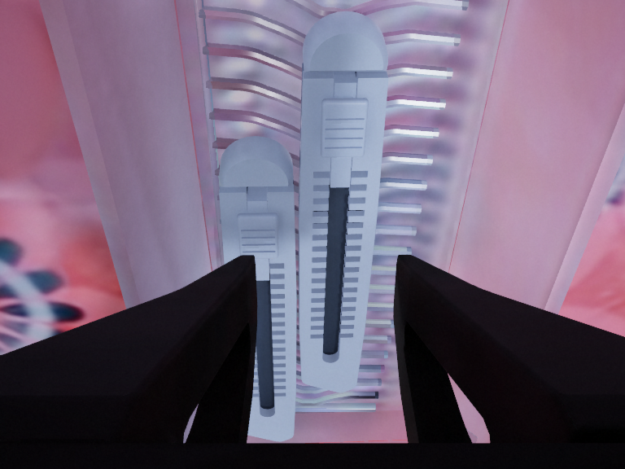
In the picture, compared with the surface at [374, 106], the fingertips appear lower.
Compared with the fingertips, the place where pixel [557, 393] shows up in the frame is lower.
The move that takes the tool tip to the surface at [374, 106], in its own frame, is 0.5in right, 0.7in up and 2.3in forward.
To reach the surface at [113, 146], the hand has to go left.
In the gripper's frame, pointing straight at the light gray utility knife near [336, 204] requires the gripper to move down.
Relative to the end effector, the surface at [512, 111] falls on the right.
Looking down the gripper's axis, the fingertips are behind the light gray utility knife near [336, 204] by 2.9in.
